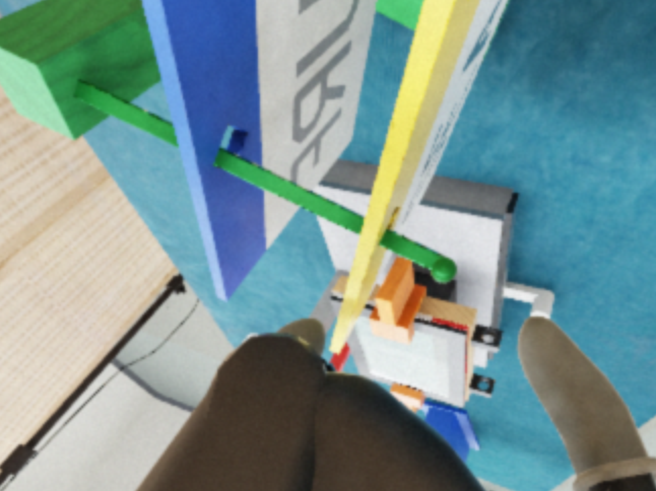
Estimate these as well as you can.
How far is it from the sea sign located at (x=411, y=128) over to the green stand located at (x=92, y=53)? 92 millimetres
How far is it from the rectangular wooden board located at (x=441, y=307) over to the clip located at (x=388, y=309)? 47 millimetres
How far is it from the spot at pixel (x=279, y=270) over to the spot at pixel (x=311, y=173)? 389 millimetres
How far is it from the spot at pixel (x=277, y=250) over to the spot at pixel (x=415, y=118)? 472 millimetres
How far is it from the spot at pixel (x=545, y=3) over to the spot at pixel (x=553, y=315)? 278 millimetres
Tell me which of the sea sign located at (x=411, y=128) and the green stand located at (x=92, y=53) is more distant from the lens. the green stand
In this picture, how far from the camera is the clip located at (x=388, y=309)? 278 millimetres
